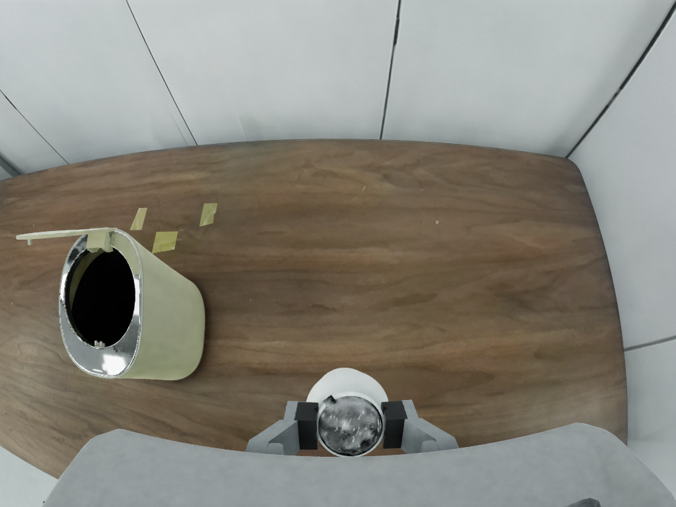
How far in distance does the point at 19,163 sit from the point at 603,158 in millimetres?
1375

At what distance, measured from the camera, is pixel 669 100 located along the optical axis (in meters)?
0.255

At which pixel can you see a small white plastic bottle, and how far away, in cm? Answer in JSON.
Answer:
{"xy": [353, 412], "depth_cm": 13.3}

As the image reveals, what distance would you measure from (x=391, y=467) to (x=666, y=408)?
0.501 metres

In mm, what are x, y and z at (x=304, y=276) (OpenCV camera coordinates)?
(-44, 31, 427)

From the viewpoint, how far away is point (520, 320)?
0.400 metres

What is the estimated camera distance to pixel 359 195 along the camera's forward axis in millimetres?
472

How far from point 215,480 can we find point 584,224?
0.610m

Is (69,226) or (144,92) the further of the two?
(144,92)

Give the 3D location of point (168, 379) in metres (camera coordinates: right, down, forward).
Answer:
(-0.207, 0.153, 0.344)

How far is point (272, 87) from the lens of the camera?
504 millimetres

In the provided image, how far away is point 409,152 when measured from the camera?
0.502 meters

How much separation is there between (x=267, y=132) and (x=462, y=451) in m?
0.633

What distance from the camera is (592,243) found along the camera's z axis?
0.443 meters

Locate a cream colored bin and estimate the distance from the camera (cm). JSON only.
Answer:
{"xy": [165, 317], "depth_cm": 29.9}

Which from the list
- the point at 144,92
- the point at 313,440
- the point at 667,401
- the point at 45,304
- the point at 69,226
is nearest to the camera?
the point at 313,440

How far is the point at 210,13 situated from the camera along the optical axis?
361 mm

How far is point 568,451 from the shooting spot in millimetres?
80

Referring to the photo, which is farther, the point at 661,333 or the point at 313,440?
the point at 661,333
